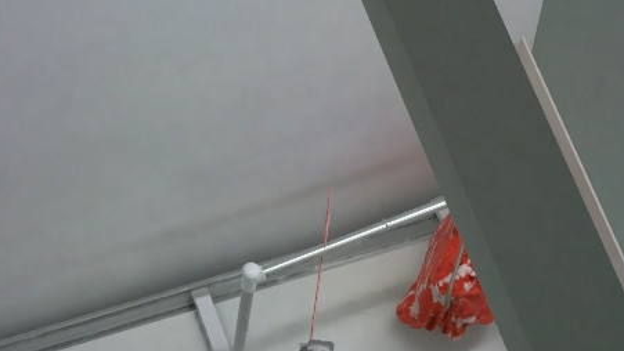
The z-distance from the camera to the surface at (198, 329) is 4.24 metres.
In camera coordinates, the surface at (139, 321) has a depth of 4.27 metres.
Taking depth into account, the surface at (139, 321) and the surface at (155, 339) are 0.06 metres apart.
The z-distance from the camera to the surface at (193, 347) is 4.22 metres.
The distance between the lens and the surface at (53, 347) is 4.24 metres.
From the viewpoint of this photo, the surface at (193, 333) is 4.23 metres away.
Looking through the camera, the surface at (155, 339) is about 4.23 metres away.
